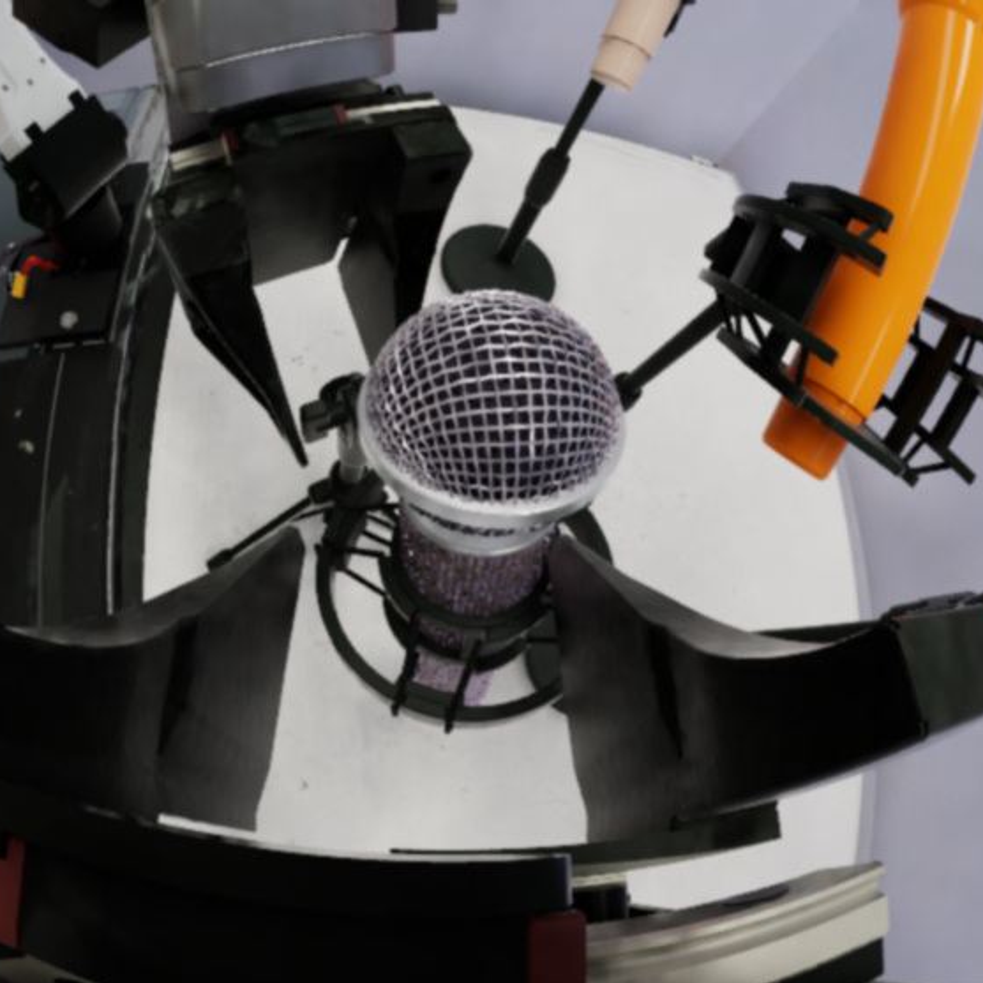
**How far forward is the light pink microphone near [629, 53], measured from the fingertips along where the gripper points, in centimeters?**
roughly 21.6 centimeters

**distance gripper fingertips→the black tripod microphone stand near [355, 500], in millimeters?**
roughly 45 millimeters

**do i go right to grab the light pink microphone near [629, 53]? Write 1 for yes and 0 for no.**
1

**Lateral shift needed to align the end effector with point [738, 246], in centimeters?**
right by 10.3 centimeters

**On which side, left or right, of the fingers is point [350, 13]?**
left

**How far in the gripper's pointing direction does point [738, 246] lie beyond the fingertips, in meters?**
roughly 0.078 meters

